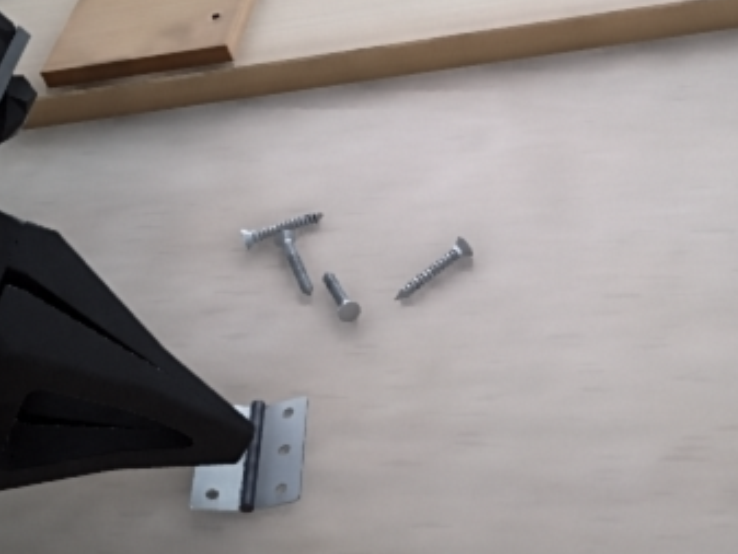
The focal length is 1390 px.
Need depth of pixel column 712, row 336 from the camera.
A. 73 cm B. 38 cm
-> B
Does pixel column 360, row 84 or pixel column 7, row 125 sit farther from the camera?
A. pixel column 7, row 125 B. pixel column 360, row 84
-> B
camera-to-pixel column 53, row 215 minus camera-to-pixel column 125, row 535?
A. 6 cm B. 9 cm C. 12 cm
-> C
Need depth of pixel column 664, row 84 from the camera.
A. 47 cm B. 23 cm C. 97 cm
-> A
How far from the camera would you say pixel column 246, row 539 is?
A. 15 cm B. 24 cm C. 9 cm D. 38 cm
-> D
